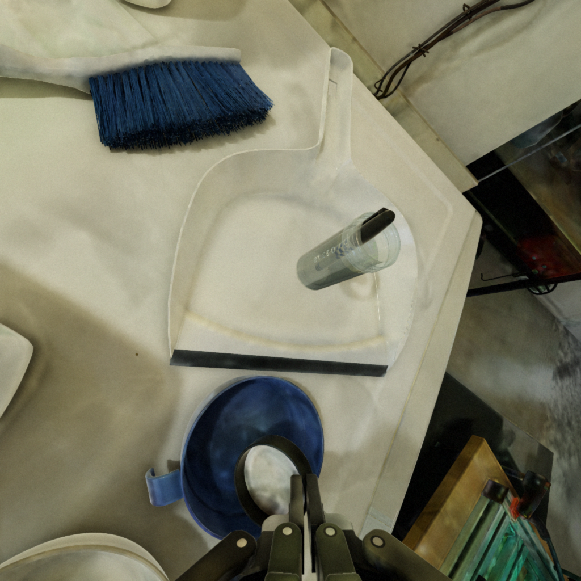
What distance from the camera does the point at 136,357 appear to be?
21.9 centimetres

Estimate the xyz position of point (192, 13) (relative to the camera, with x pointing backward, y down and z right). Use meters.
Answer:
(-0.296, -0.299, -0.106)

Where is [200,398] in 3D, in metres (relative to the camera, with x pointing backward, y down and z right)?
(-0.232, 0.092, -0.076)

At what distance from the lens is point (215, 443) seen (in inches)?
8.99

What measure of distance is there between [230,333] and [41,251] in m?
0.154

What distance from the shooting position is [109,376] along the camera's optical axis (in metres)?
0.209

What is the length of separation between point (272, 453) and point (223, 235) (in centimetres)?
18.8

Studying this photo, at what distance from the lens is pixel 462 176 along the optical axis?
20.77 inches

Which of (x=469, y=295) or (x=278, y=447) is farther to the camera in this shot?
(x=469, y=295)

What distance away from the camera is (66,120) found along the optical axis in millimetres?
228

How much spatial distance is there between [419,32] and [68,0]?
17.18 inches

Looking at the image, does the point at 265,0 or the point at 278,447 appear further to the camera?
the point at 265,0

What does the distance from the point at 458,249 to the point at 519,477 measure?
1.853 ft

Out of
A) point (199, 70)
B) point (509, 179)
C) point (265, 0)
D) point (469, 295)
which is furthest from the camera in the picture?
point (469, 295)

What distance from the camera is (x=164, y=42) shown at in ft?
0.906

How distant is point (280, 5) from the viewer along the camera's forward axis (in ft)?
1.142

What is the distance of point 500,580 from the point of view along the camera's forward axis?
507 mm
